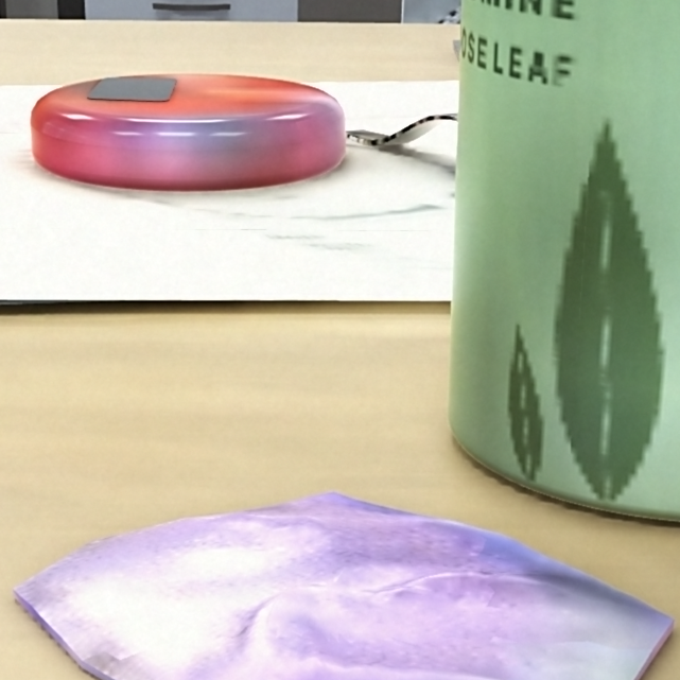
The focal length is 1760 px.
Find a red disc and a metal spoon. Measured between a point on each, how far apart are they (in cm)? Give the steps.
Red disc: at (288, 141), depth ≈ 48.6 cm
Metal spoon: at (381, 139), depth ≈ 53.4 cm
Offset in the image plane ≈ 2.9 cm
Depth offset = 53.4 − 48.6 = 4.8 cm
Distance = √(offset in the image plane² + depth offset²) = √(2.9² + 4.8²) = 5.6 cm
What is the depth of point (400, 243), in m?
0.435
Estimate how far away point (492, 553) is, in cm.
26.4
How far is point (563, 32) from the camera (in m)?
0.263
